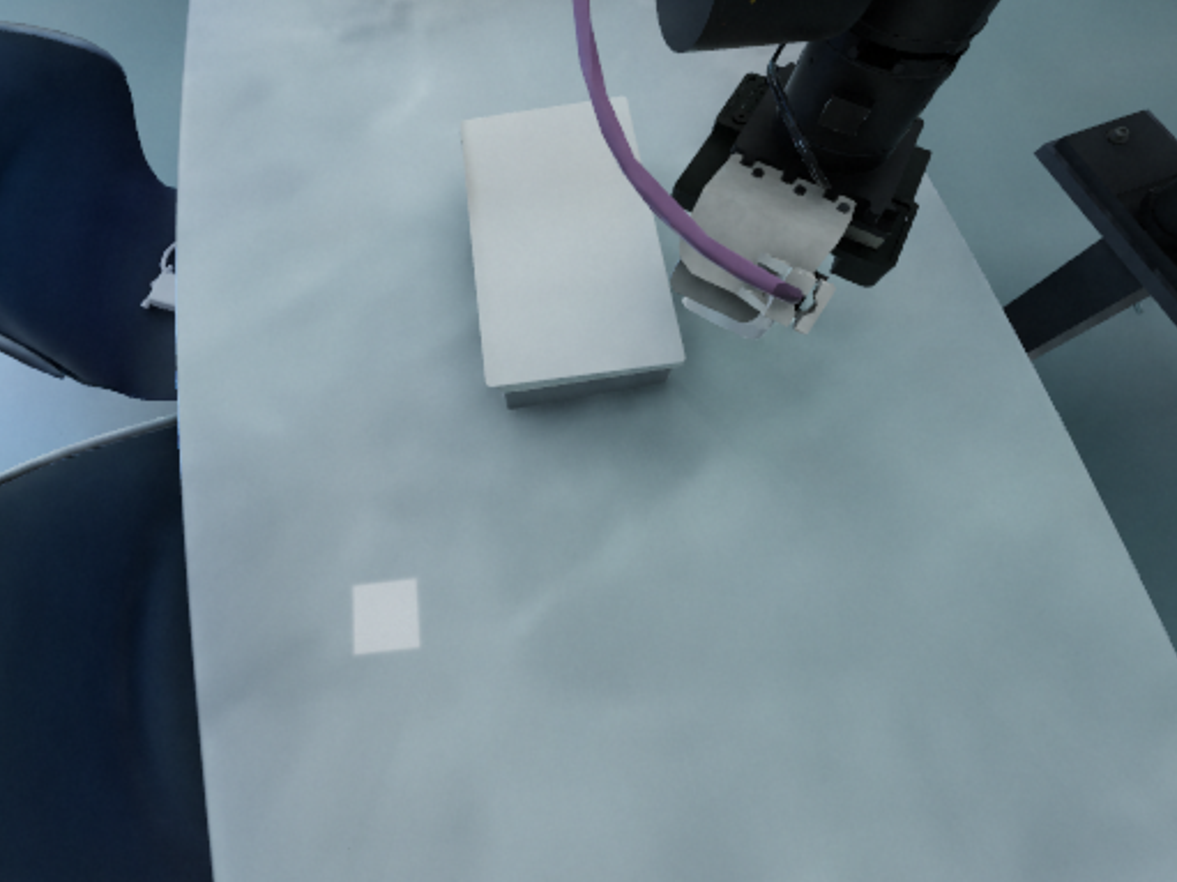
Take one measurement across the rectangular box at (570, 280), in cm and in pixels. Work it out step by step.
Real size: about 24.7 cm
Edges: (540, 108), (590, 395)
Size in pixels = sqrt((590 - 540)^2 + (395 - 108)^2) = 291 px
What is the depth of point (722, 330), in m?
0.50
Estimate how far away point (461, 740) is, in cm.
41.5
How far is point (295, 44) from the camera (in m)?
0.66
